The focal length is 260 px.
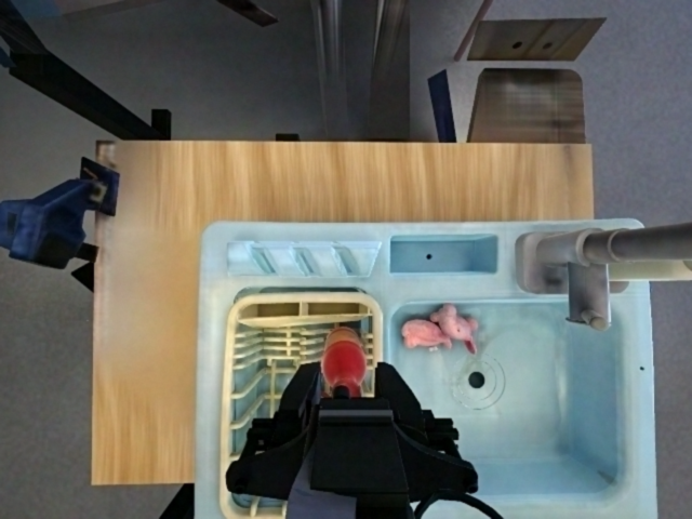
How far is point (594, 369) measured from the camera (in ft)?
0.834

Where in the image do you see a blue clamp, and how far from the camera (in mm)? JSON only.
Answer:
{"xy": [55, 226], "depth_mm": 247}

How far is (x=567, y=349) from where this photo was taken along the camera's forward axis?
0.281m

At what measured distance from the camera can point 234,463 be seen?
0.107m

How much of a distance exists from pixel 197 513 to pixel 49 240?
0.274m

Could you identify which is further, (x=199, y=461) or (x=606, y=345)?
(x=606, y=345)

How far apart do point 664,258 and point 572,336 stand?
0.175 metres

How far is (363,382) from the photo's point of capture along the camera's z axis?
9.42 inches

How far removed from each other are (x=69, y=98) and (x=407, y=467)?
1.015 metres

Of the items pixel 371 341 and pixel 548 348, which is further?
pixel 548 348

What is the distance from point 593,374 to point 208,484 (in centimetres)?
36.3

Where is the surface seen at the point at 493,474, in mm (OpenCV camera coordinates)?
(144, 209, 257)

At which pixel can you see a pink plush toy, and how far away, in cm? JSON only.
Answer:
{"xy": [412, 333], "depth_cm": 26.9}

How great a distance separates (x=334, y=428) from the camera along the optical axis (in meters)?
0.081

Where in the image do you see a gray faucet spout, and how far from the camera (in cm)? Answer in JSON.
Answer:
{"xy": [626, 243], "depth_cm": 15.2}

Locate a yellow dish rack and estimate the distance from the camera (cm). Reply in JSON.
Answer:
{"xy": [290, 307], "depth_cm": 25.9}

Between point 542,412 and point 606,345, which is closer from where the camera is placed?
point 606,345

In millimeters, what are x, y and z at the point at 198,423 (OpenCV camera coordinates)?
(-124, 137, 222)

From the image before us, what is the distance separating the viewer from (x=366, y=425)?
3.21 inches

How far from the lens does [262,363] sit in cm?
27.7

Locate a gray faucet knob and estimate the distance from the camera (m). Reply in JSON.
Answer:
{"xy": [593, 320], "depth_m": 0.155}

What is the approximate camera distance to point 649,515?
0.225m
